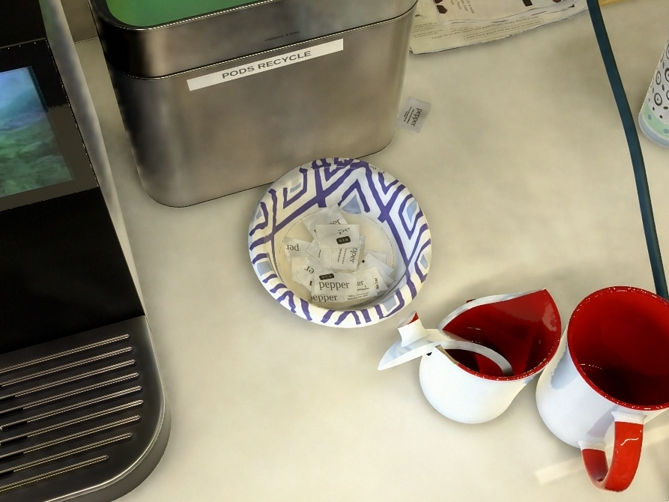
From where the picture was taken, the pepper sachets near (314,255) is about seventy centimetres away.
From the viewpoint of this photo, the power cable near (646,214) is sixty-three centimetres away.
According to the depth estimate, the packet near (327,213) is seventy-two centimetres from the camera.
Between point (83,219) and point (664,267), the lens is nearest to point (83,219).
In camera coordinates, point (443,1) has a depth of eighty-five centimetres.
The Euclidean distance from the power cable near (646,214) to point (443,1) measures thirty-four centimetres.
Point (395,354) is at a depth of sixty-one centimetres.
